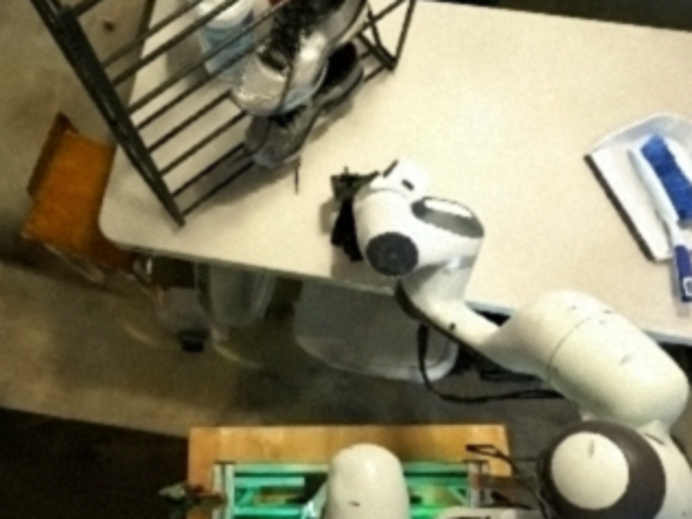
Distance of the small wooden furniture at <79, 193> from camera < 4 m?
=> Yes.
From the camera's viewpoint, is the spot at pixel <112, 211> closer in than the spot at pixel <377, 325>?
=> Yes.
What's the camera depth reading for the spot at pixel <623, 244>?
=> 1.23 m.
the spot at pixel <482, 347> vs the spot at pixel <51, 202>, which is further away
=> The spot at pixel <51, 202>.
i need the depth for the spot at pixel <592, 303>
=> 0.76 m.
